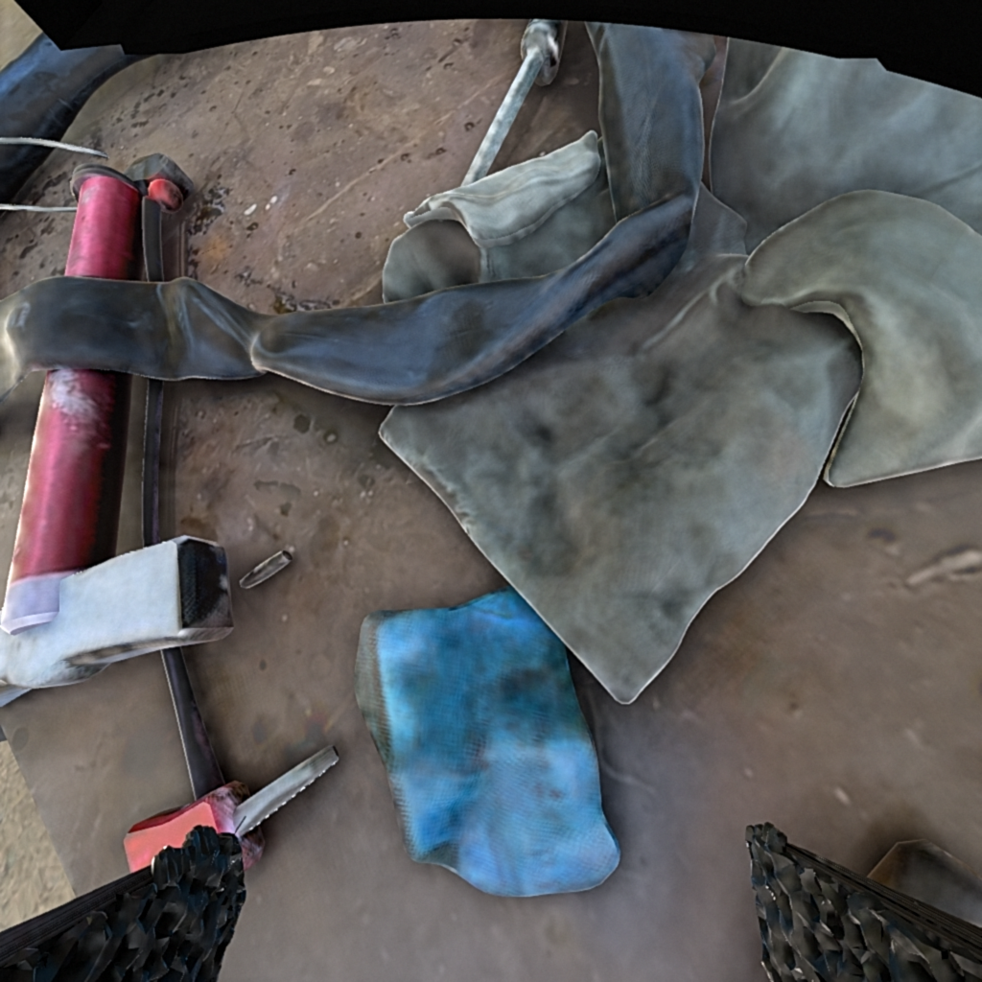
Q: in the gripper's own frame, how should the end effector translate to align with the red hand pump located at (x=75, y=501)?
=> 16.6 cm left; 6.2 cm up
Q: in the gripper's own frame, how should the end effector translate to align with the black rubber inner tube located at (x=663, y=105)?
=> 4.9 cm right; 17.6 cm up
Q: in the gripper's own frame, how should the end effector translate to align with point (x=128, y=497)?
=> 17.6 cm left; 6.3 cm up
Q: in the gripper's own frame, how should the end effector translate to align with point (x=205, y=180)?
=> 17.4 cm left; 25.6 cm up
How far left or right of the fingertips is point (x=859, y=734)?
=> 10.4 cm right
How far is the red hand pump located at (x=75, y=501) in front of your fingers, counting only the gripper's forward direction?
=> approx. 10.2 cm
